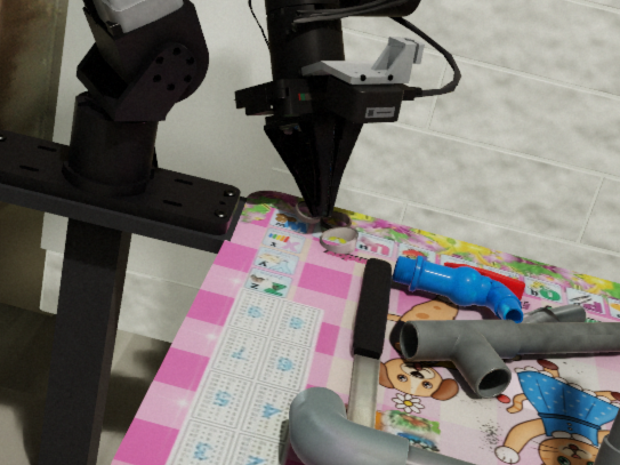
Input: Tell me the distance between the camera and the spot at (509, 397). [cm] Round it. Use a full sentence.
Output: The distance between the camera and the spot at (509, 397) comes out to 69 cm.
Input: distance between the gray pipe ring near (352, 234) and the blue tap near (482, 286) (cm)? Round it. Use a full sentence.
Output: A straight line from the gray pipe ring near (352, 234) to the blue tap near (482, 286) would be 11 cm long.
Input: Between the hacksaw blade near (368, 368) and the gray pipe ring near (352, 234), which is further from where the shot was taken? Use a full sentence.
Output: Comparing the gray pipe ring near (352, 234) with the hacksaw blade near (368, 368), the object at greater depth is the gray pipe ring.
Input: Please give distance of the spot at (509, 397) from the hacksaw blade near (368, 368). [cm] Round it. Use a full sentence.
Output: The hacksaw blade near (368, 368) lies at a distance from the spot at (509, 397) of about 9 cm.
